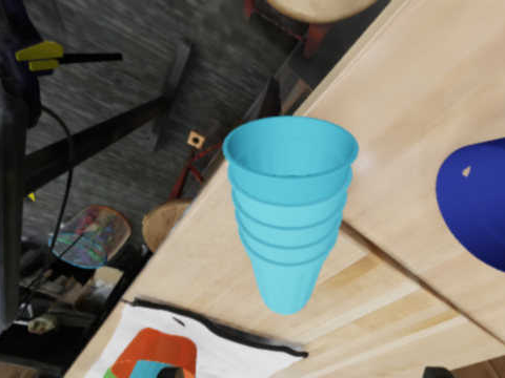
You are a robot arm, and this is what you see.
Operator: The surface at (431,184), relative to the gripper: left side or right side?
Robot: Right, judging by the image.
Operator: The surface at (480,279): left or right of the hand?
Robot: Right, no doubt.
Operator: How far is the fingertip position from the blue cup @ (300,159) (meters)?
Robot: roughly 0.12 m
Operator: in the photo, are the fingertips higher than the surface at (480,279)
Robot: No.
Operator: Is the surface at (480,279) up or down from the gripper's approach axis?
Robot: Move down.
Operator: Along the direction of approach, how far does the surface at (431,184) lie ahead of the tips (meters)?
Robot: I'd say 0.11 m.
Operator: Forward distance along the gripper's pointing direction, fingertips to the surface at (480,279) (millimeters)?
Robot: The surface at (480,279) is 149 mm ahead.
